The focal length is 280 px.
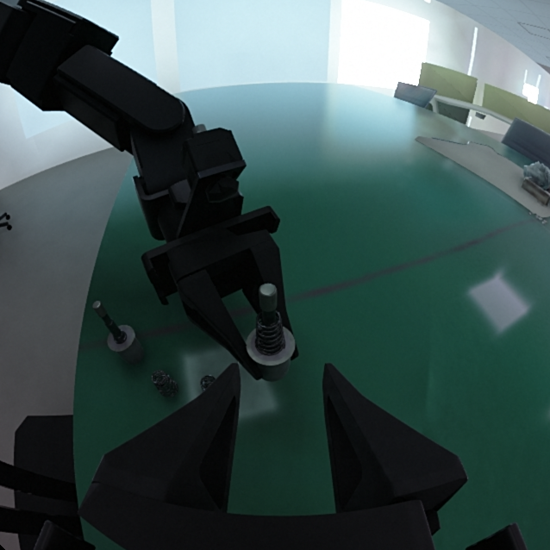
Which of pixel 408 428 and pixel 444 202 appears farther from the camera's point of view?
pixel 444 202

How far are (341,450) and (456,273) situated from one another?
0.341 metres

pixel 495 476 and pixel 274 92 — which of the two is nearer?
pixel 495 476

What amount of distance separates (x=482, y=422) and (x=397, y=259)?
237 millimetres

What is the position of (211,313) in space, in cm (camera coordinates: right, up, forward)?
(-3.8, -2.3, 16.2)

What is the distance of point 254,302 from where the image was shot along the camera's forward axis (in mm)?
216

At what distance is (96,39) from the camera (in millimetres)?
165

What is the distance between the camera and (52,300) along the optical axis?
4.071 feet

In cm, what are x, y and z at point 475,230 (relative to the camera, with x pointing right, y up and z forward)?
(36.7, 7.8, 40.6)

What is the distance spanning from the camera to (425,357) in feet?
0.813

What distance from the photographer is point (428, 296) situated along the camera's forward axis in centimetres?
30.4

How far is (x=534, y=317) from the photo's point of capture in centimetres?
26.5

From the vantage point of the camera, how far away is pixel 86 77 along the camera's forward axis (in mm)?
159

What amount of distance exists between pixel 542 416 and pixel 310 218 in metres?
0.427

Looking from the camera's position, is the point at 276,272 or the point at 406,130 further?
the point at 406,130

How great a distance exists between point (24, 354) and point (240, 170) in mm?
1619

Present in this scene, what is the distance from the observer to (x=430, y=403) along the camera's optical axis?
0.212m
